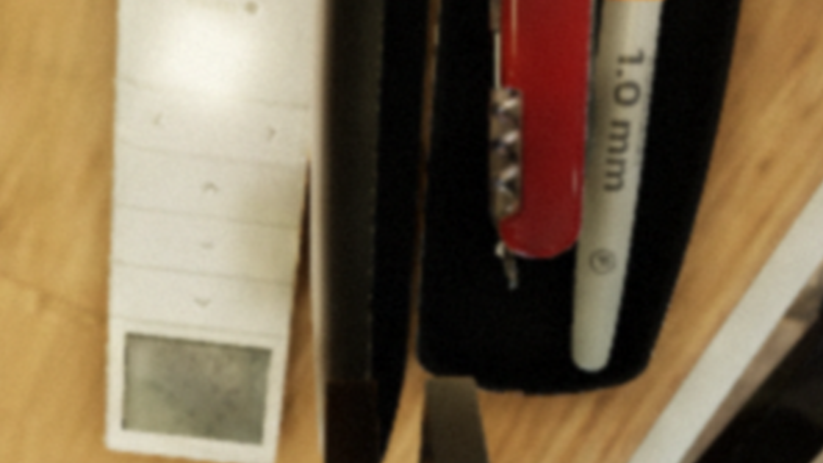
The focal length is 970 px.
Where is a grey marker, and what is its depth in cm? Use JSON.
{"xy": [611, 217], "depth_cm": 22.0}
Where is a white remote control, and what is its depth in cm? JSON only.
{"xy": [170, 273], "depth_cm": 22.6}
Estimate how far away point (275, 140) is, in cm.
21.4
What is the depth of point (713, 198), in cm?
23.3
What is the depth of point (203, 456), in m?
0.245
